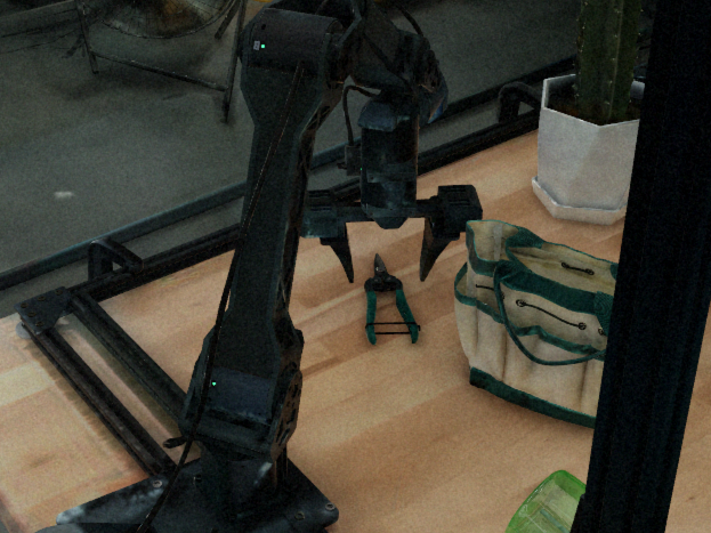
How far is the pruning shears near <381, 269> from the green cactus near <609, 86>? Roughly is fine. Approximately 33cm.
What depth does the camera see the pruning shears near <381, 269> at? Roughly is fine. Approximately 136cm.
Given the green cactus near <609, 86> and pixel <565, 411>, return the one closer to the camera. Pixel <565, 411>.
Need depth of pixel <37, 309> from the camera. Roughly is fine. Approximately 127cm.
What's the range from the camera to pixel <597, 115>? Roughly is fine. Approximately 143cm.
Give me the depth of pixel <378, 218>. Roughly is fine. Approximately 124cm.
